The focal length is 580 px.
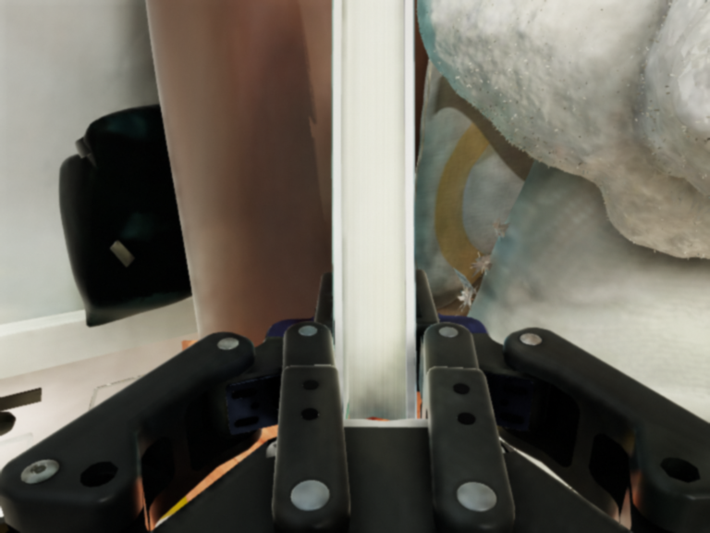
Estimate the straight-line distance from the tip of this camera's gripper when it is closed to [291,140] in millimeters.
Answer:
247

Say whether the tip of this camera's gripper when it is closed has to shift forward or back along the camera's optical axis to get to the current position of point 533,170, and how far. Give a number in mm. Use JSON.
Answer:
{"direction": "forward", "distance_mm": 53}

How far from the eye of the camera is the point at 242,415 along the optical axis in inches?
5.38

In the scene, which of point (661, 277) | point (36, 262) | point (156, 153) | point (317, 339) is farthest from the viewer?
point (36, 262)

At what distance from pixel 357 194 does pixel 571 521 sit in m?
0.089

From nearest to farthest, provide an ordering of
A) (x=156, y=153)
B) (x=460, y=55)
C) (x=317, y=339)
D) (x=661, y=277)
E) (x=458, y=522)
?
1. (x=458, y=522)
2. (x=317, y=339)
3. (x=460, y=55)
4. (x=661, y=277)
5. (x=156, y=153)

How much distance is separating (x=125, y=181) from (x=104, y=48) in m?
0.194

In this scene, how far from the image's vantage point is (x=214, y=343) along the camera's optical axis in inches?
5.36

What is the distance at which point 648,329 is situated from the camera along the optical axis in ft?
0.689

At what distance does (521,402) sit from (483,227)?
20.4 centimetres

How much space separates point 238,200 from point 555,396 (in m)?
0.318

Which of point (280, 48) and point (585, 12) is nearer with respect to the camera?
point (585, 12)

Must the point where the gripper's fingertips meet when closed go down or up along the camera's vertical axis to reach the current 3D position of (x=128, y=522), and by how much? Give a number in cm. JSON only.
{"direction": "down", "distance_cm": 3.2}

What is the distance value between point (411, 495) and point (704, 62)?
0.093 m

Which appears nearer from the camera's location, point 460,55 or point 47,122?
point 460,55

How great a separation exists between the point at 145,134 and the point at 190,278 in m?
0.271

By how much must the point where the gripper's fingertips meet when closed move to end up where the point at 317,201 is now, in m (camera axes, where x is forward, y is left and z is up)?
(0.223, 0.032, 0.057)

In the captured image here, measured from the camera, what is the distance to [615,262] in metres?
0.210

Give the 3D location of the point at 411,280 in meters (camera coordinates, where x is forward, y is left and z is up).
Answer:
(0.147, -0.014, -0.004)

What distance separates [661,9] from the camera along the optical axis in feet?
0.482

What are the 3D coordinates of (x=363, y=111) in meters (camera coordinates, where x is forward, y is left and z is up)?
(0.149, -0.002, 0.040)

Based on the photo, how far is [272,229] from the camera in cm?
41.4

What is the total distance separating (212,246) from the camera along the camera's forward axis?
1.437ft

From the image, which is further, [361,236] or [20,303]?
[20,303]

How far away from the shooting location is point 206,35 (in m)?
0.420

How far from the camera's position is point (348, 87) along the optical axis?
0.487 feet

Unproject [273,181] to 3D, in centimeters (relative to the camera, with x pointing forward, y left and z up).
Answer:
(41.2, 5.8, 6.0)
